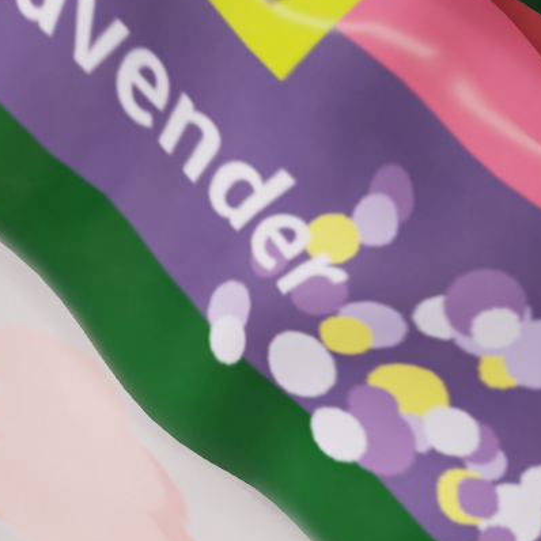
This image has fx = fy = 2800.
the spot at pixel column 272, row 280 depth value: 540 millimetres
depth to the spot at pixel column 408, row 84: 521 millimetres
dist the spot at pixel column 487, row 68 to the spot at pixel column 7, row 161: 95 millimetres
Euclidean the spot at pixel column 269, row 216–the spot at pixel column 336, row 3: 45 millimetres
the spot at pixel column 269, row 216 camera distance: 537 millimetres
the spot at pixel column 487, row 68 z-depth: 523 millimetres
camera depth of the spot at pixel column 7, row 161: 542 millimetres
